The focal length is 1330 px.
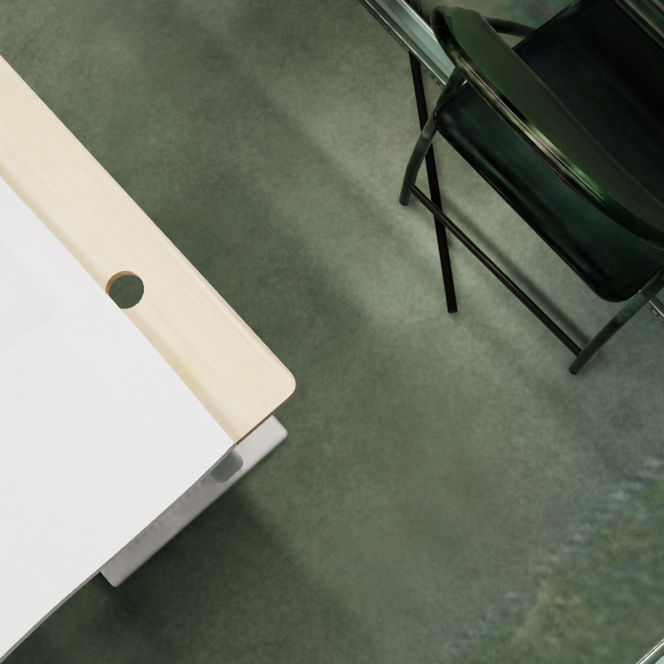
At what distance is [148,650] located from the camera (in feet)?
7.129

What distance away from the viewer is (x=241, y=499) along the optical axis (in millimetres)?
2216

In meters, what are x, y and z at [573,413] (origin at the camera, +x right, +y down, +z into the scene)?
(0.400, 0.134, 2.207)

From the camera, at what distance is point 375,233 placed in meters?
2.300

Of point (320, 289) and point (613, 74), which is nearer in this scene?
point (613, 74)

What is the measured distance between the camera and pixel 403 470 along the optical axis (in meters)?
2.207

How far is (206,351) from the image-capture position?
1.648 m

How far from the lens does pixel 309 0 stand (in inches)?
94.74

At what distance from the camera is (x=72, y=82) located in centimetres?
240.5

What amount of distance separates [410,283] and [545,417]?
32.2cm

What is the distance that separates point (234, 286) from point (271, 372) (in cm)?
68.0

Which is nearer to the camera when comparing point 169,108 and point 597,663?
point 597,663

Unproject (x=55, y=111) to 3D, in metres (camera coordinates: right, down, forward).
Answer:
(-0.501, -0.400, 2.394)

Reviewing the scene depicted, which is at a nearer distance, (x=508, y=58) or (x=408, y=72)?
(x=508, y=58)

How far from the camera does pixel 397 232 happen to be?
229.7 centimetres

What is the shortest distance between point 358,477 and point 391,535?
10.9cm

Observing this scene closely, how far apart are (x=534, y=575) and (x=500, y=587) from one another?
58 mm
